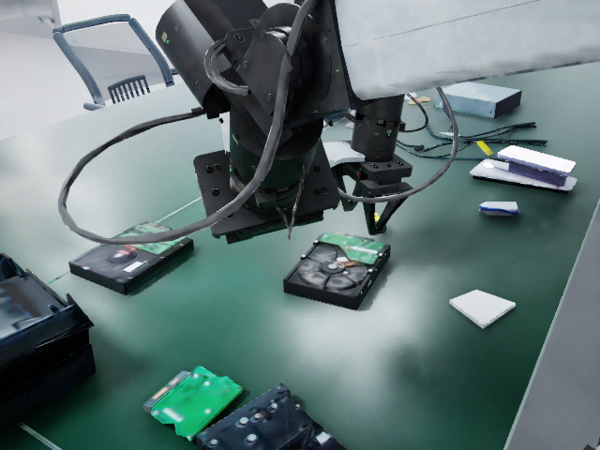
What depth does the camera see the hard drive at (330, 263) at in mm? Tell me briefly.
791 millimetres, roughly.
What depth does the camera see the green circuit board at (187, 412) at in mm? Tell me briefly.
576 millimetres, roughly.
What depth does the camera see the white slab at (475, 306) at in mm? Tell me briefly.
735 millimetres, roughly.
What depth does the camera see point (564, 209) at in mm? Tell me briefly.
988 millimetres, roughly.
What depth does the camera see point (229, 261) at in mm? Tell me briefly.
852 millimetres, roughly.
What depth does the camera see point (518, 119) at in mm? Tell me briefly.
1427 millimetres, roughly.
